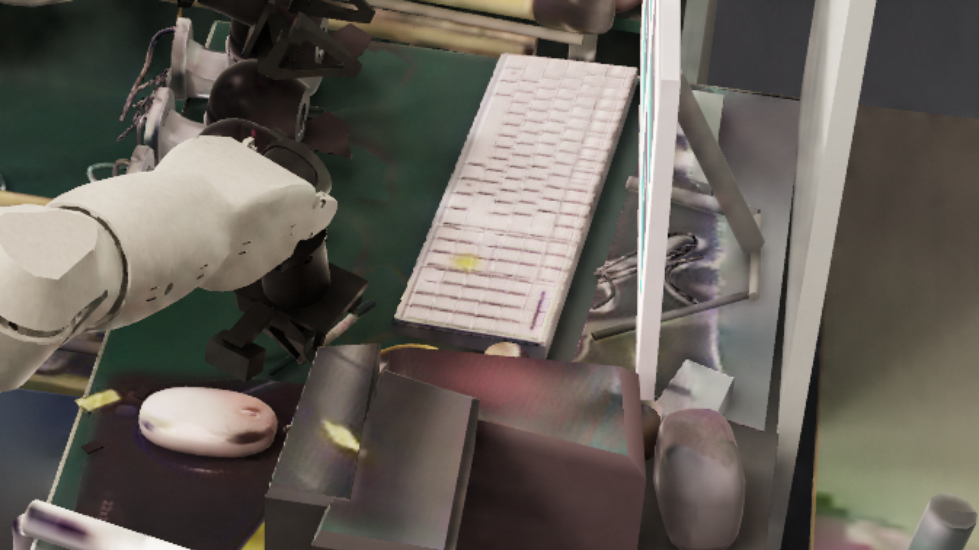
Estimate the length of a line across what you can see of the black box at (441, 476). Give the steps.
Actual size ≈ 29.7 cm
Endpoints: (278, 461), (644, 496)
Size in the image = √((644 - 278)² + (496 - 461)²) = 368 px
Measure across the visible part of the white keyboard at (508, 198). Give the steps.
Actual size ≈ 14.6 cm
Endpoints: (449, 179), (590, 225)
Size in the image = √((590 - 449)² + (225 - 179)²) = 148 px
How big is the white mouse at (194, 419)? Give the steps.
Actual size ≈ 11.6 cm
Endpoints: (139, 413), (276, 430)
Size in the image = √((276 - 139)² + (430 - 413)²) = 138 px
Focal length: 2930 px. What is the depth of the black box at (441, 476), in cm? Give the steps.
Distance from the camera = focal length · actual size / size in the image = 2930 · 29.7 / 368 = 236.5 cm
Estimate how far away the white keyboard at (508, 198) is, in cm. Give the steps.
Distance from the camera = focal length · actual size / size in the image = 2930 · 14.6 / 148 = 289.0 cm
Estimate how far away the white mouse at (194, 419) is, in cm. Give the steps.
Distance from the camera = focal length · actual size / size in the image = 2930 · 11.6 / 138 = 246.3 cm
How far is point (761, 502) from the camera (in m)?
2.504
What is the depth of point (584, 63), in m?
2.935
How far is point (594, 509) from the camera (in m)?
2.348
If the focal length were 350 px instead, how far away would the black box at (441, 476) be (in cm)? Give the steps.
Distance from the camera = focal length · actual size / size in the image = 350 · 29.7 / 368 = 28.2 cm
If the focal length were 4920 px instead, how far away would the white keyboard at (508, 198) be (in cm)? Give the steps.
Distance from the camera = focal length · actual size / size in the image = 4920 · 14.6 / 148 = 485.4 cm
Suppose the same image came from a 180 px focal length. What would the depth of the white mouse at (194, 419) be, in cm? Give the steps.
Distance from the camera = focal length · actual size / size in the image = 180 · 11.6 / 138 = 15.1 cm
